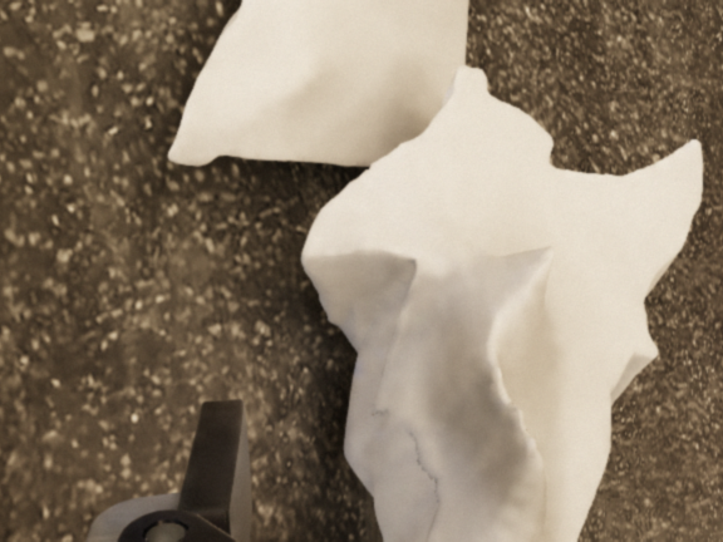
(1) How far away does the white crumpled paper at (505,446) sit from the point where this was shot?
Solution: I'd say 16.2 cm.
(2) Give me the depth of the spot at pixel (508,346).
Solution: The depth is 17.0 cm.
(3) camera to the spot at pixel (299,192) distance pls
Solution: 25.7 cm.
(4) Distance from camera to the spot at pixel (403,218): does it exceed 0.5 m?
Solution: No.
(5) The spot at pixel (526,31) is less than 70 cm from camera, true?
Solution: Yes.
